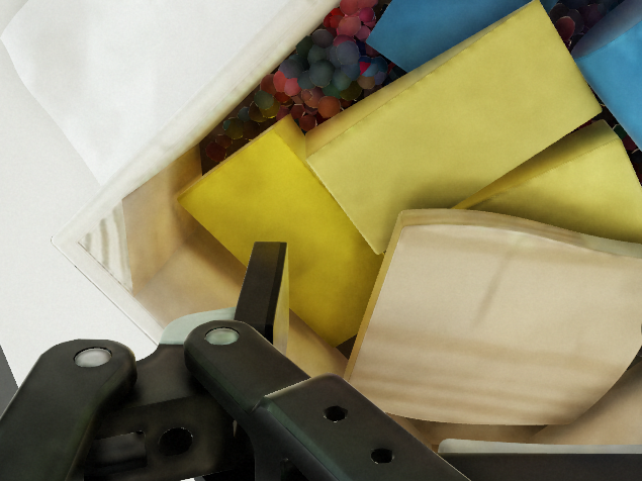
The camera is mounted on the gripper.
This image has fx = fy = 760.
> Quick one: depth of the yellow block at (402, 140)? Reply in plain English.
Close to 7 inches.
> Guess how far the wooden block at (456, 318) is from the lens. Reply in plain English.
The wooden block at (456, 318) sits about 7 inches away.
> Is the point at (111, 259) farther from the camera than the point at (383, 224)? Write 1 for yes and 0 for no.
0
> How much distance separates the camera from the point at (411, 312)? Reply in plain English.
It's 7 inches away.
